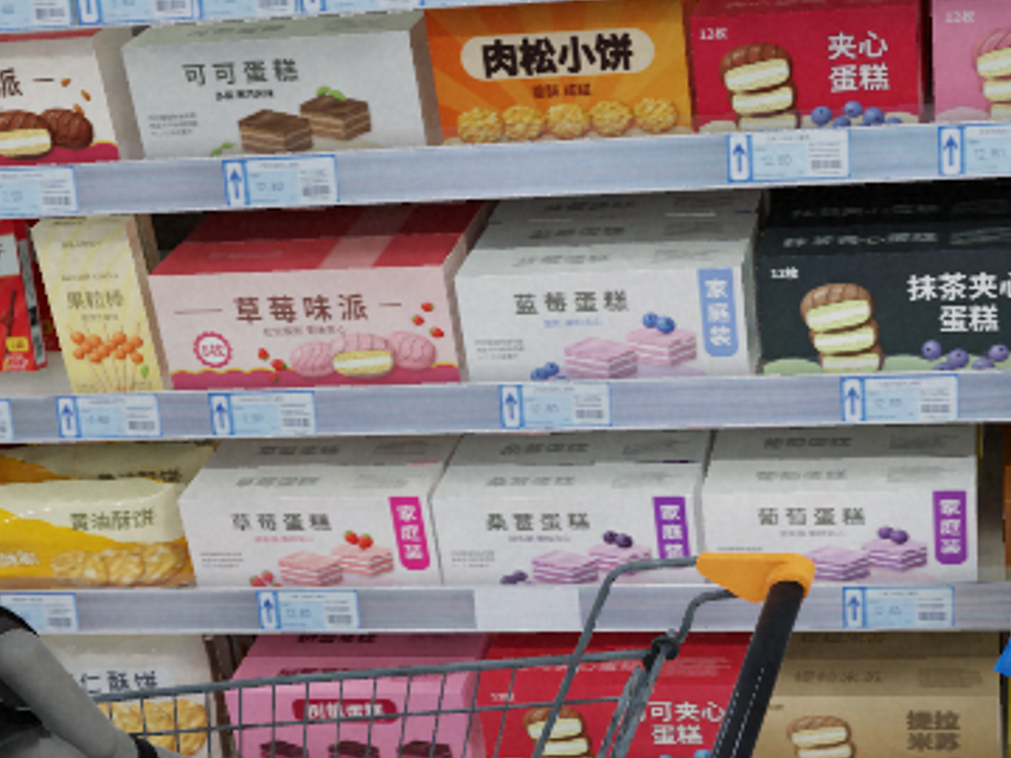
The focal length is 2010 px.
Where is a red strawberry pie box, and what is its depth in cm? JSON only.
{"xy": [366, 315], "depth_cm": 165.2}
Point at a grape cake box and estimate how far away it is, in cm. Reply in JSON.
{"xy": [933, 495], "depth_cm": 166.3}
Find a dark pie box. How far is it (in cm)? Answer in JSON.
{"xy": [936, 310], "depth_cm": 158.1}
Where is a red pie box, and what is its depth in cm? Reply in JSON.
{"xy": [787, 60], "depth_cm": 149.9}
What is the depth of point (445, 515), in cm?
173.8
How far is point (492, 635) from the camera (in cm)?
194.2
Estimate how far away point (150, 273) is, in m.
1.71
